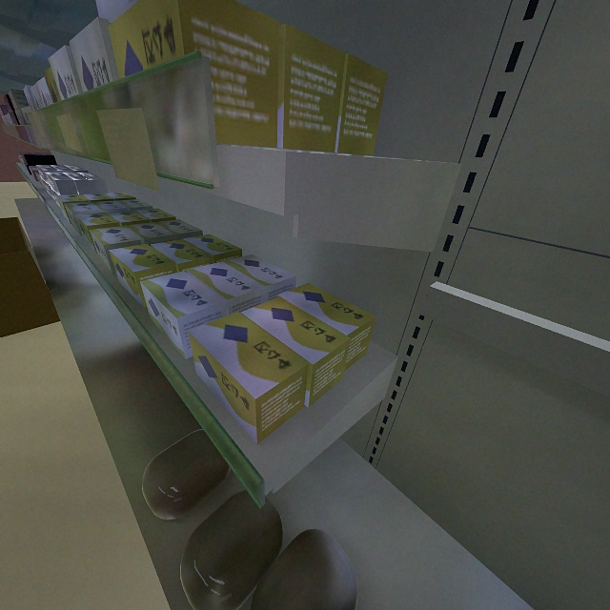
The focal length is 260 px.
Could you check which is nearer to the camera, point column 247, row 557 or the dark rounded block at column 163, row 494?
A: the dark rounded block at column 163, row 494 B: point column 247, row 557
B
Estimate the camera's range to point column 229, row 70.
A: 22.3 centimetres B: 13.1 centimetres
B
Is point column 254, row 530 in front of point column 276, row 22, as seen from the camera?
A: No B: Yes
A
What's the distance to point column 138, row 272 from the camera position?
A: 19.1 centimetres B: 34.7 centimetres C: 10.5 centimetres D: 63.2 centimetres
B
From where the camera sits, does point column 276, row 584 lie nearer than point column 239, row 65?
A: Yes B: No
B
